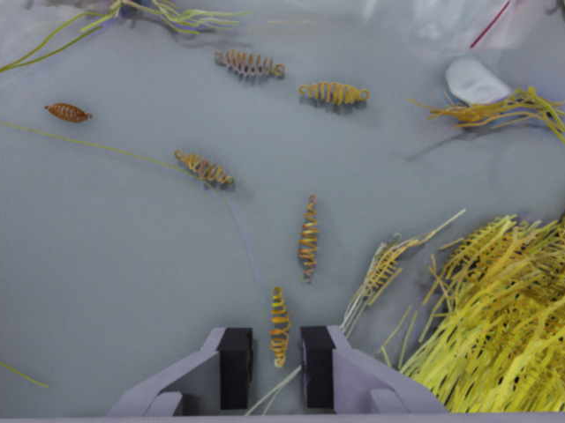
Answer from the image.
the orange-yellow coil at pixel (271, 332) camera range: 89mm
dist pixel (329, 100) to the thin yellow strand at pixel (2, 70): 148mm
lens-to-thin yellow strand at pixel (2, 70) distance: 89mm
the white scrap at pixel (481, 95) camera distance: 97mm
3D dist pixel (444, 70) to the orange-yellow coil at pixel (271, 332): 143mm
depth at pixel (35, 234): 93mm
